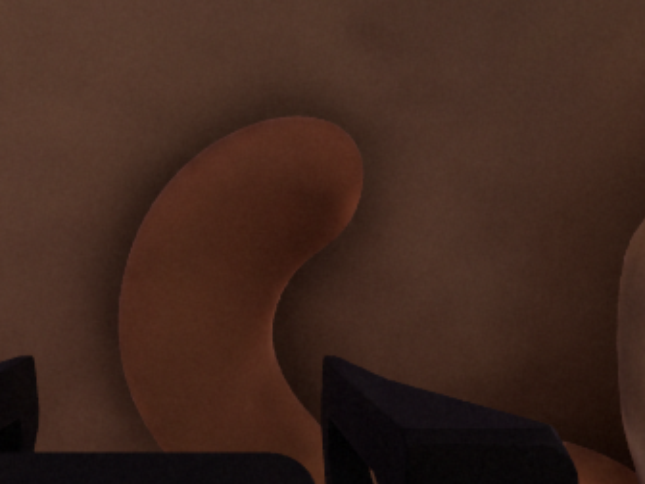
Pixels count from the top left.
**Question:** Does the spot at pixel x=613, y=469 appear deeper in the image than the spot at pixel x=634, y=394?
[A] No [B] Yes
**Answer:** [B] Yes

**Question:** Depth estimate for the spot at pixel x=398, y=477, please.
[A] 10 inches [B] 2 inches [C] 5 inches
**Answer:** [C] 5 inches

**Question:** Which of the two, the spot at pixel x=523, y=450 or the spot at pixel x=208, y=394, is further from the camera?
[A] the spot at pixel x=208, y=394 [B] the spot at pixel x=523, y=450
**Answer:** [A] the spot at pixel x=208, y=394

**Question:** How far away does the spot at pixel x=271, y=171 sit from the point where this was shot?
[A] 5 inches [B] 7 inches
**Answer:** [B] 7 inches

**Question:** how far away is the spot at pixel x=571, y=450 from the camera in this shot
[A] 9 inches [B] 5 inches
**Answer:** [A] 9 inches

